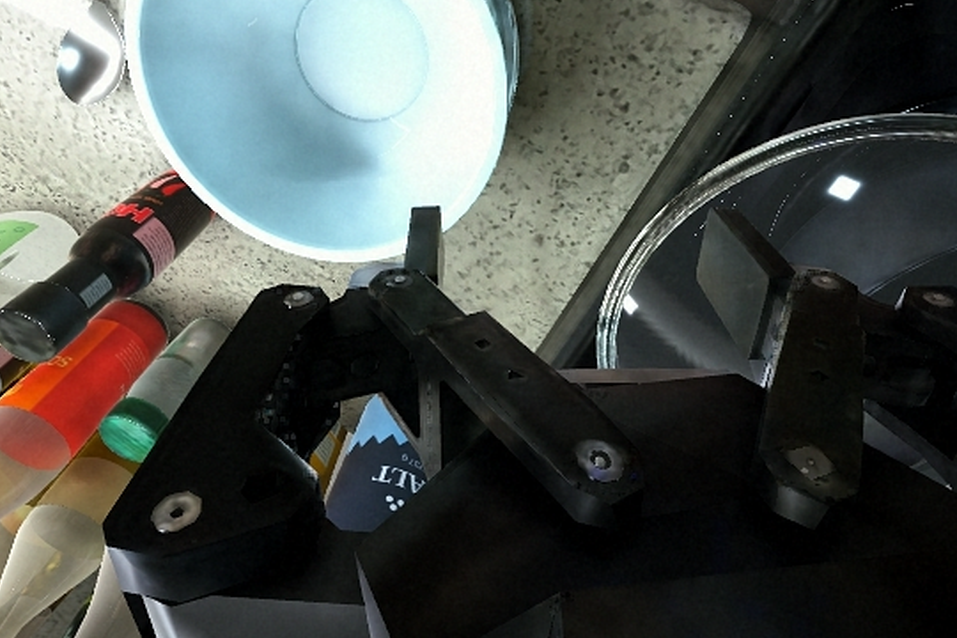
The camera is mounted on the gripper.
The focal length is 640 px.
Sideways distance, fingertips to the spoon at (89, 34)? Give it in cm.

25.6 centimetres left, roughly.

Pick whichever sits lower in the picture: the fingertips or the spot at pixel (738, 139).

The fingertips are lower in the picture.

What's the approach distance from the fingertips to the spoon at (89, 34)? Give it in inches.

About 10.3 inches along the axis.

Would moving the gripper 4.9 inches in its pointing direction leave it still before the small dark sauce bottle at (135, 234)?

yes

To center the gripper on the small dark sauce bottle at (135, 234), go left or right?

Left.

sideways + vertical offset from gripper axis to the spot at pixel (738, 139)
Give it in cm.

Aligning the claw with the spot at pixel (738, 139) in the gripper's frame takes 10.8 centimetres right and 2.3 centimetres down.

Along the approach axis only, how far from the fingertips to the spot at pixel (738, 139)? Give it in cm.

14.7 centimetres in the pointing direction.

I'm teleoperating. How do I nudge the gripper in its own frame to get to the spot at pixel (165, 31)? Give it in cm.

In the tool frame, the offset from the fingertips to the spot at pixel (165, 31) is 17.3 centimetres left, 2.3 centimetres up and 17.9 centimetres forward.

